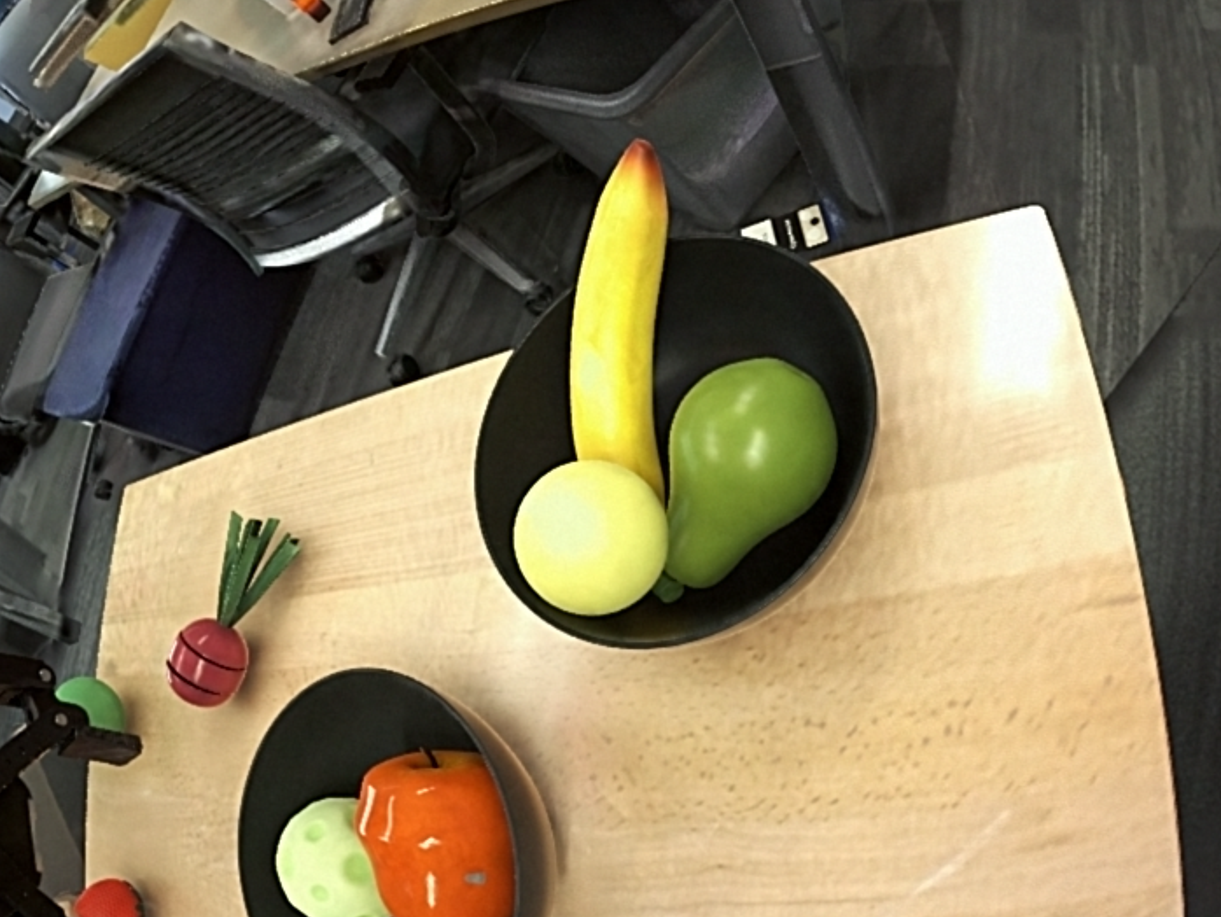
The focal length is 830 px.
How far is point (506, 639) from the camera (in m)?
0.385
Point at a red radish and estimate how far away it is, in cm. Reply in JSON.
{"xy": [196, 657], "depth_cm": 41.7}
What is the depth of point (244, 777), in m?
0.428
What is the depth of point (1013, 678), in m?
0.287
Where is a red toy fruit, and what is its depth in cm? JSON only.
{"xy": [100, 910], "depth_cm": 39.3}
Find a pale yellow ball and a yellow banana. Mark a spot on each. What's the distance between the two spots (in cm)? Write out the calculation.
Pale yellow ball: at (586, 559), depth: about 29.0 cm
Yellow banana: at (611, 384), depth: about 33.8 cm
Gap across the image: about 6.5 cm
Depth gap = 33.8 - 29.0 = 4.8 cm
Straight-line distance = sqrt(gap across the image^2 + depth gap^2) = sqrt(6.5^2 + 4.8^2) = 8.1 cm
